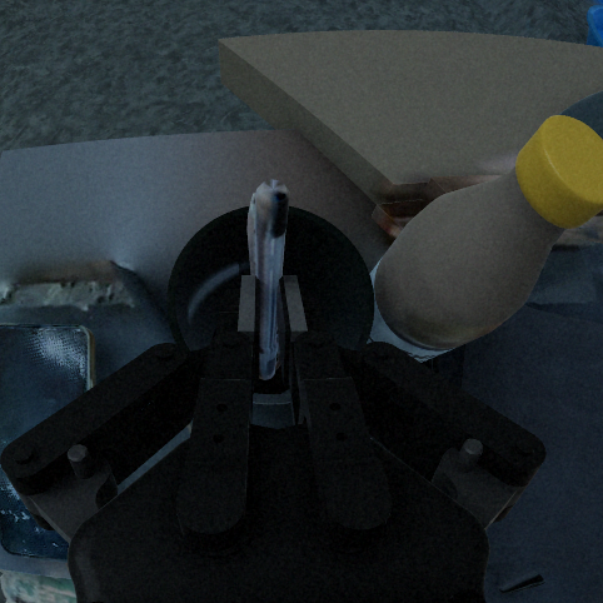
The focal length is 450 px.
Is it more than 0.2 meters from the camera to pixel (x=124, y=571)? no
What is the true 3D distance from pixel (x=208, y=528) to pixel (x=588, y=194) (metres)? 0.119 meters
What's the range from the camera to pixel (x=320, y=342) (metres)? 0.125 meters
Pixel (x=344, y=207) or pixel (x=588, y=194): which one is nearer the camera? pixel (x=588, y=194)
Now determine: pixel (x=208, y=528) or pixel (x=18, y=399), which is farther from the camera? pixel (x=18, y=399)
What distance is pixel (x=11, y=329) from the camera at (metres)? 0.252 meters
If I drew a straight line from pixel (x=18, y=399) to pixel (x=11, y=329), how long would it be (metres)? 0.047 meters
